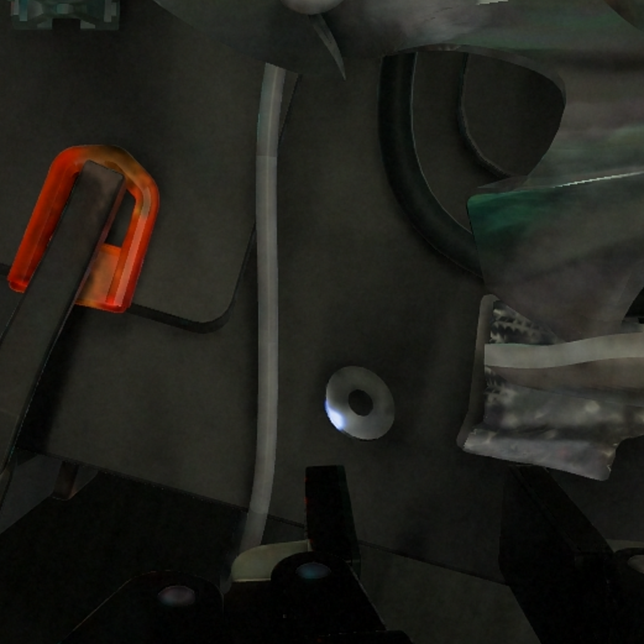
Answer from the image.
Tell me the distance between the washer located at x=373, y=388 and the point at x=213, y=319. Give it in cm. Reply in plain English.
My estimate is 4.6 centimetres.
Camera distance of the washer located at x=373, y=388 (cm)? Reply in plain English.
Around 23.9 centimetres.
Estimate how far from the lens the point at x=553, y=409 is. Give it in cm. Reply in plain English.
Estimated at 23.7 centimetres.
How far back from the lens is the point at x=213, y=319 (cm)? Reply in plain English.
The camera is 22.7 centimetres from the point at x=213, y=319.
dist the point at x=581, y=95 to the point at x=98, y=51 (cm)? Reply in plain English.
Straight line: 16.4 centimetres.
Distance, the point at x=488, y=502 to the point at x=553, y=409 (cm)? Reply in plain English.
Straight line: 3.0 centimetres.
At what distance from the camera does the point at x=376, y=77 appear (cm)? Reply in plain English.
24.3 centimetres.
